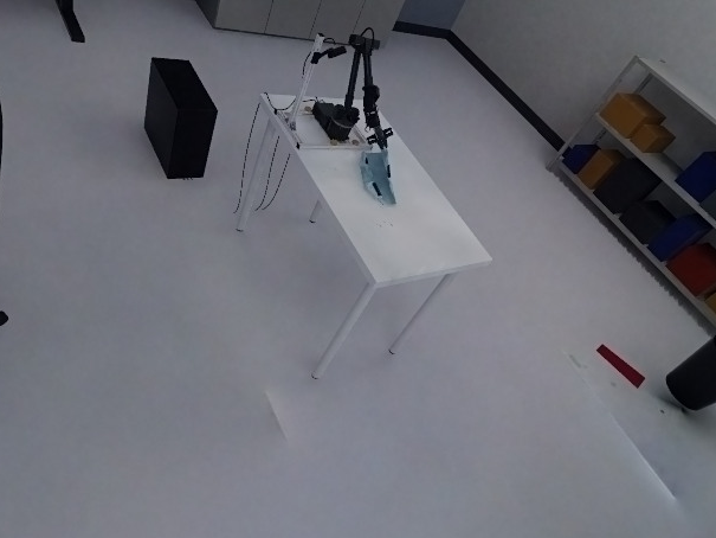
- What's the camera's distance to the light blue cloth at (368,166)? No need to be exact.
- The camera sees the light blue cloth at (368,166) at a depth of 2.0 m.
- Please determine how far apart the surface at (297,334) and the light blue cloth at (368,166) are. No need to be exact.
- distance from the surface at (297,334) to the light blue cloth at (368,166) is roughly 0.8 m
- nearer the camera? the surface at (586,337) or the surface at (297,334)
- From the camera's viewpoint, the closer of the surface at (586,337) and the surface at (297,334) is the surface at (297,334).
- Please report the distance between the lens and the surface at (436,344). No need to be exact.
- The camera's distance to the surface at (436,344) comes out to 2.6 m.
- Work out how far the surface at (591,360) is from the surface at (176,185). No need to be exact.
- The surface at (591,360) and the surface at (176,185) are 2.5 m apart.
